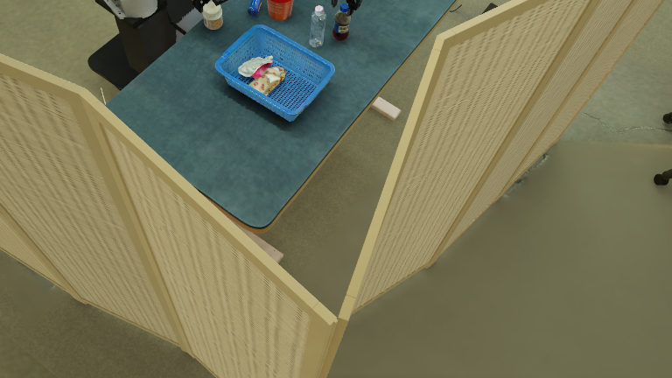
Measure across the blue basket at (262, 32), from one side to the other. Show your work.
True size ≈ 25.8 cm
Opposite edges: (255, 100), (291, 40)
Apparent size = √((291 - 255)² + (100 - 40)²) = 70 px
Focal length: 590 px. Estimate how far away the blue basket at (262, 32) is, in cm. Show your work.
Depth = focal length × true size / apparent size = 590 × 25.8 / 70 = 217.5 cm
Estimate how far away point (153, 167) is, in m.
0.886
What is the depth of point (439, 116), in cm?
133.3
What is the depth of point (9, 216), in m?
1.725
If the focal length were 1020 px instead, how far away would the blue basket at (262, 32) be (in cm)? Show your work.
Depth = focal length × true size / apparent size = 1020 × 25.8 / 70 = 375.9 cm
